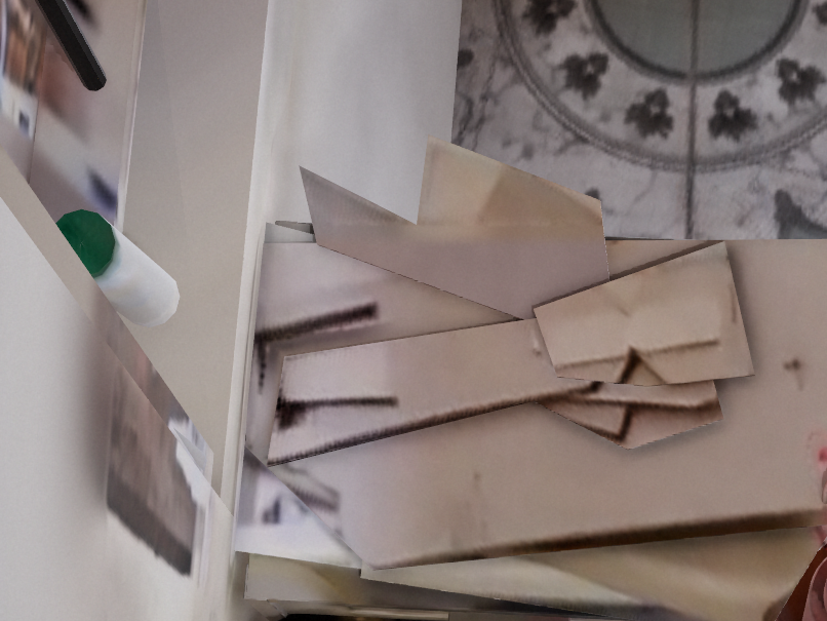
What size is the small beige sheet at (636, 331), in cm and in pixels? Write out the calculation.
Physical size ~ 11.2 cm
Opposite edges: (548, 351), (739, 308)
Size in the image = sqrt((739 - 548)**2 + (351 - 308)**2) = 196 px
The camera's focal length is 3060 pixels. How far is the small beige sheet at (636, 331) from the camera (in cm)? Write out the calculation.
Distance from the camera = focal length * physical size / size in the image = 3060 * 11.2 / 196 = 174.9 cm
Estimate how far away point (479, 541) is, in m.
1.726
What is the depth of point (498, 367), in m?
1.748
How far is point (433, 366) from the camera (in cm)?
175.2
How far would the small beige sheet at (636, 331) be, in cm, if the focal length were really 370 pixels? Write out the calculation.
Distance from the camera = focal length * physical size / size in the image = 370 * 11.2 / 196 = 21.1 cm
